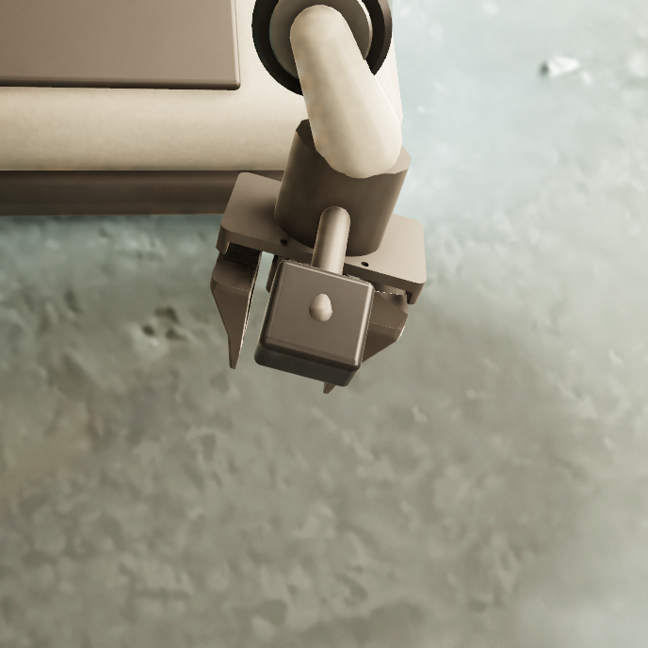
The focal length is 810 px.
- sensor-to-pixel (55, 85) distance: 585 mm.
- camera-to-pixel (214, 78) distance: 605 mm.
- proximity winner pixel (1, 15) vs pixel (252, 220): Pixel (252, 220).
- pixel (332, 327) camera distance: 322 mm.
